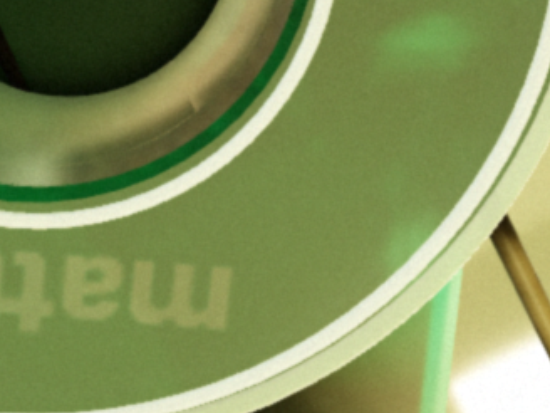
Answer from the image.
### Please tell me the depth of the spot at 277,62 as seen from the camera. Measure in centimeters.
That's 8 cm.

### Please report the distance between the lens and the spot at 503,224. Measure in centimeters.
Roughly 10 cm from the viewpoint.

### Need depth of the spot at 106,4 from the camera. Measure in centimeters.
Its depth is about 10 cm.

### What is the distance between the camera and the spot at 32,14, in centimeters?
I'd estimate 10 cm.

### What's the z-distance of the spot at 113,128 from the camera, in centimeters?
It's about 9 cm away.

